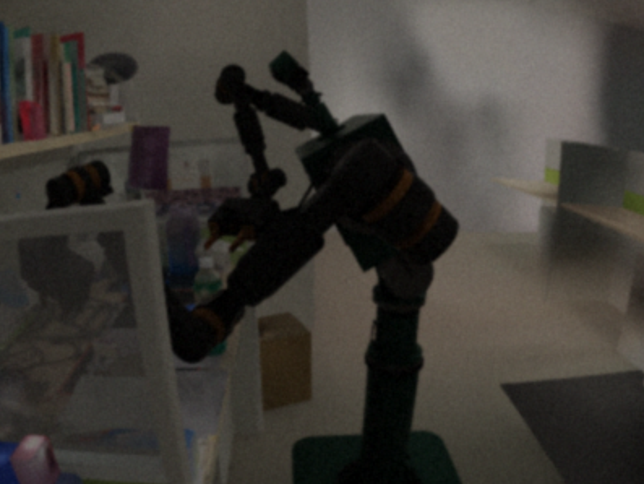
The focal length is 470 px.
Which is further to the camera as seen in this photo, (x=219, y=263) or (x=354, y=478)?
(x=219, y=263)

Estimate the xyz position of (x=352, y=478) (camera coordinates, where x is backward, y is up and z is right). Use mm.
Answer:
(-1207, -652, 100)

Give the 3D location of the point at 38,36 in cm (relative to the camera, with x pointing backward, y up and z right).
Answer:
(-85.9, 48.3, -60.8)

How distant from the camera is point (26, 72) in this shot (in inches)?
31.41

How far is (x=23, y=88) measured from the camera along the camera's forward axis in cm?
79.7

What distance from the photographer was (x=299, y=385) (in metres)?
2.043

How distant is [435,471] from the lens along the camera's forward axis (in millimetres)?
1279

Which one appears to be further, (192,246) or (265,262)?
(192,246)

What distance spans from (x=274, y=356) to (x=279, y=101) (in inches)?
43.66

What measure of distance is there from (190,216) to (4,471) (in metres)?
1.181

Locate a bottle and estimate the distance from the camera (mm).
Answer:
[184, 250], 1478 mm

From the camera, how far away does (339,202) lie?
59.0 centimetres

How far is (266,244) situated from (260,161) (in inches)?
23.67

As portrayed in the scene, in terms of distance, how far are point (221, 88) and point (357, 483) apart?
3.795ft

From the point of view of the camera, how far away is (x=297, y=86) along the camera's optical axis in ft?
2.979

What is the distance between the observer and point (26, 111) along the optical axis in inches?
29.48

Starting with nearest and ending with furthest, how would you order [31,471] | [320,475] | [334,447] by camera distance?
[31,471]
[320,475]
[334,447]

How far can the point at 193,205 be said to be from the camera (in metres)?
1.528
